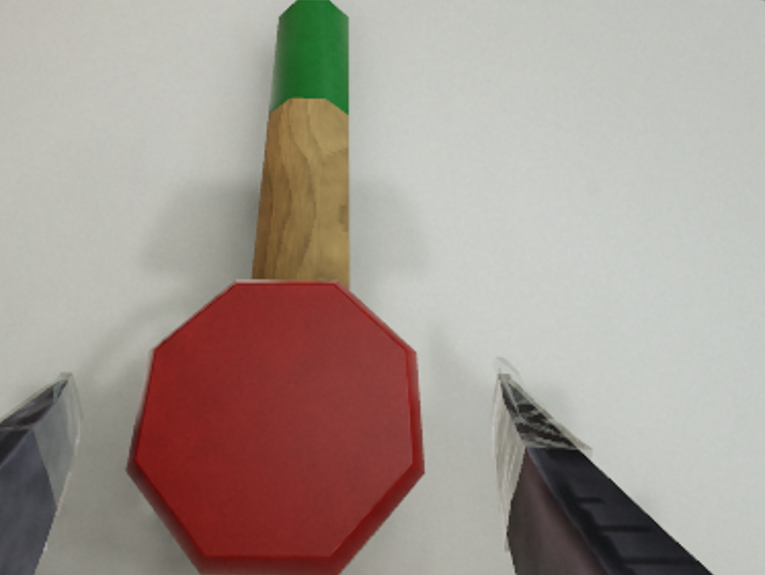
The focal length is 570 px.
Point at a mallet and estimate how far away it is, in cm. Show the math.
Position in the image: (243, 483)
Opposite edges: (133, 428), (421, 428)
Size in the image = 421 − 133 = 288 px
Actual size ≈ 4.1 cm
Distance = focal length × actual size / size in the image = 570 × 4.1 / 288 = 8.1 cm
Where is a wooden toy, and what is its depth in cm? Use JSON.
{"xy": [294, 247], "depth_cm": 12.4}
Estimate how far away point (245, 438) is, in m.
0.079
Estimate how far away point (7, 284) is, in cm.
16.2
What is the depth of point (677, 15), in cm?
19.7
